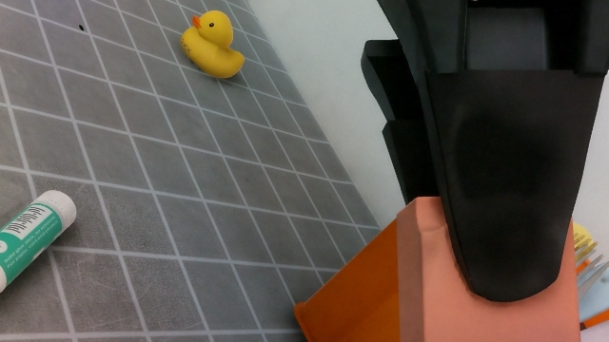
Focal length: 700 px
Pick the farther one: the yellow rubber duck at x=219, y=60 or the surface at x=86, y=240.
The yellow rubber duck at x=219, y=60
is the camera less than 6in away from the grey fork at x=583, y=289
No
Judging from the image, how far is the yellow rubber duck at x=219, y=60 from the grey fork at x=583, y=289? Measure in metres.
0.328m
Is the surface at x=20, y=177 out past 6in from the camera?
Yes
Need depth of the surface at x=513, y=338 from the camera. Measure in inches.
6.0in
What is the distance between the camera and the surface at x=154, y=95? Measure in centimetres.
48.8cm
